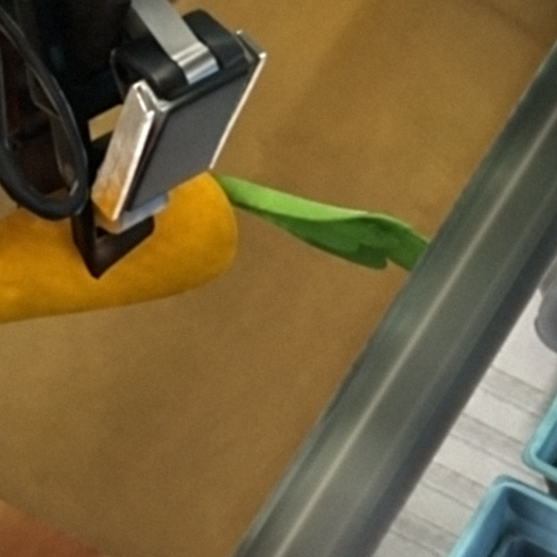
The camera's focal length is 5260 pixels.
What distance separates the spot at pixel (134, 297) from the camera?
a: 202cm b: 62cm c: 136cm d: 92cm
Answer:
c
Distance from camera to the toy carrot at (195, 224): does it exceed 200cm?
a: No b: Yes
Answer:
a
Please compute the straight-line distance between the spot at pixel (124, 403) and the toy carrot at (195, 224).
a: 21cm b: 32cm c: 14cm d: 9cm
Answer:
a
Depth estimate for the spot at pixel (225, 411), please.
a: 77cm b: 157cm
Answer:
b
